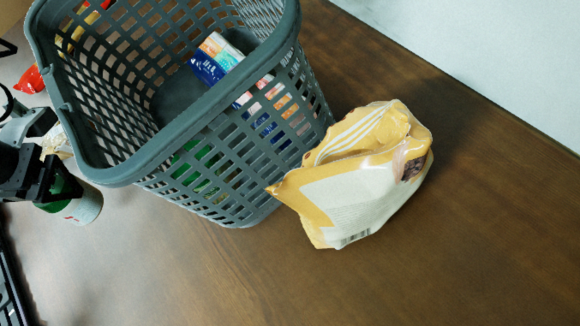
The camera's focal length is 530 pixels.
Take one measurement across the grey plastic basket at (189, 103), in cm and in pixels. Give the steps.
Actual size: about 37.2 cm
Edges: (55, 113), (331, 113)
Size in pixels = 331 - 55 = 276 px
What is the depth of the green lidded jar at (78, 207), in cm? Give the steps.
Actual size: about 6.6 cm
Edges: (69, 222), (93, 185)
Size in pixels = sqrt((93 - 69)^2 + (222 - 185)^2) = 44 px
Distance = focal length * actual size / size in pixels = 530 * 6.6 / 44 = 79.5 cm
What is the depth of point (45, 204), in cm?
77.5
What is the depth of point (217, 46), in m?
0.88
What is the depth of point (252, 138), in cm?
62.5
